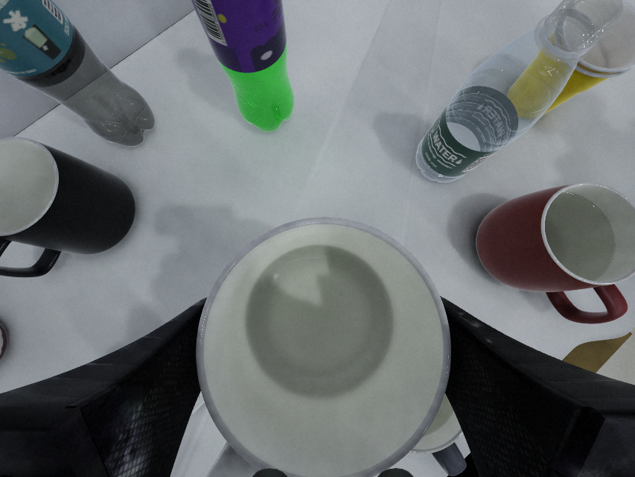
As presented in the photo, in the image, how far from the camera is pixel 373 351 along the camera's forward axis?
6.45 inches

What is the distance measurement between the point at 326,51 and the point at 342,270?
294 mm

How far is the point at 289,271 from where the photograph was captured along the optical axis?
0.17 meters

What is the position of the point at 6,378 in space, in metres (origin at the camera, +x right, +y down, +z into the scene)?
(-0.317, 0.143, 0.270)

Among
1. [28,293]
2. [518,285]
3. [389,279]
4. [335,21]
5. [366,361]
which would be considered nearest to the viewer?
[389,279]

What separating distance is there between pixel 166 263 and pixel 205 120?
17.0cm

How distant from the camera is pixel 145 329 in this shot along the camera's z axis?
27.9cm

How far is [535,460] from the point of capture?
0.06 metres

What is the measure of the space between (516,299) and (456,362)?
25.2 cm

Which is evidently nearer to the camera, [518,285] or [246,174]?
[518,285]

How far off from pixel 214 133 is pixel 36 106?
20.6 cm

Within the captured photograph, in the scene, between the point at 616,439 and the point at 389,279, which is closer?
the point at 616,439

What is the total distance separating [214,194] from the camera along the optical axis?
0.30 m

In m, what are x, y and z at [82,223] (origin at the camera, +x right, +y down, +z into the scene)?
(-0.208, -0.013, 0.236)

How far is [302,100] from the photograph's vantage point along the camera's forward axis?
322mm

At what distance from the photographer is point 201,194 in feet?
0.99

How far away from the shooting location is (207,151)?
31.1cm
